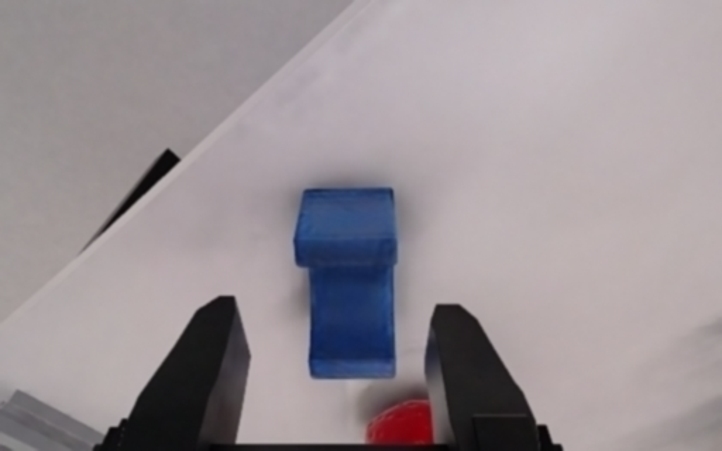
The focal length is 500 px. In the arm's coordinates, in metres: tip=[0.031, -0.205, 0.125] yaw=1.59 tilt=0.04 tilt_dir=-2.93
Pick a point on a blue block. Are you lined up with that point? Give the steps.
Blue block: pixel (354, 322)
Going straight down, the gripper lands at: (341, 261)
Offset right in the picture ≈ 0.005 m
Offset up in the picture ≈ -0.022 m
Picture right, in the arm's axes = (cos(yaw), sin(yaw)) = (cos(1.59), sin(1.59)) = (-0.019, 1.000)
Picture up, in the arm's axes = (-sin(yaw), cos(yaw)) = (-1.000, -0.019)
Move = offset right * picture right + offset up * picture up = 0.005 * (-0.019, 1.000) + (-0.022) * (-1.000, -0.019) = (0.022, 0.005) m
Target = tip + move = (0.031, -0.205) + (0.022, 0.005) = (0.053, -0.200) m
Length of the move = sqrt(0.022^2 + 0.005^2) = 0.023 m
Lined up (within 0.02 m)? 0.023 >= 0.02, so no
